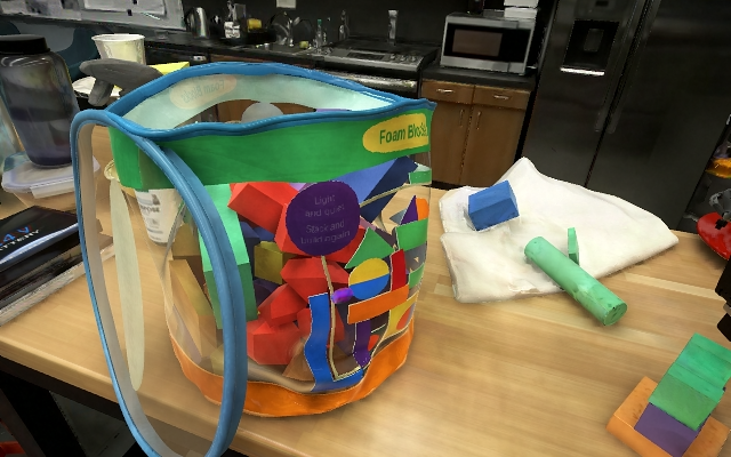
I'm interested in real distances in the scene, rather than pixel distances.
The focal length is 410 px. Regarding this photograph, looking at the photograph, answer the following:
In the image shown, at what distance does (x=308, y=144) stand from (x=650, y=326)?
0.498 m

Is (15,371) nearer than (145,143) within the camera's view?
No

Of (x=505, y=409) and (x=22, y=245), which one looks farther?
(x=22, y=245)

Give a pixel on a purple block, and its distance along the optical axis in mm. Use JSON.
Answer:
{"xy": [669, 441], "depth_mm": 347}

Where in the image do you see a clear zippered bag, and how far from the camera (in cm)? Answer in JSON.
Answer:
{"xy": [213, 167], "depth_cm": 27.5}

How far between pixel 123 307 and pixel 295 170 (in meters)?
0.198

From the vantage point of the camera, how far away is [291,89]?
525 mm

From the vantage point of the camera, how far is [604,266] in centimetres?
60.0

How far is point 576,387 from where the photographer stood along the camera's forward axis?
0.435 meters

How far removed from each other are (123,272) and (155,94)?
6.94 inches

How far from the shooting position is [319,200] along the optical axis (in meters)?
0.300

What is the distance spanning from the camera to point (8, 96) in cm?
63.8

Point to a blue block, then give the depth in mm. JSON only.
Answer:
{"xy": [488, 209], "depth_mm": 667}

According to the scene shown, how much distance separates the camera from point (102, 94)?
0.531 metres

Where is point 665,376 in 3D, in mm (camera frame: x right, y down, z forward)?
(245, 121, 335)

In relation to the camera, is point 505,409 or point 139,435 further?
point 505,409

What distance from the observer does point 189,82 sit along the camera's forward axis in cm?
43.6

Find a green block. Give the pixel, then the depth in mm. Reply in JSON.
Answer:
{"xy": [603, 297], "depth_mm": 507}

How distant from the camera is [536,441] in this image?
38.2 cm

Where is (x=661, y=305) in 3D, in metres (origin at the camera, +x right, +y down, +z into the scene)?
(0.399, 0.104, 0.552)

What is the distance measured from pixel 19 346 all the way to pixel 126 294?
0.244 metres
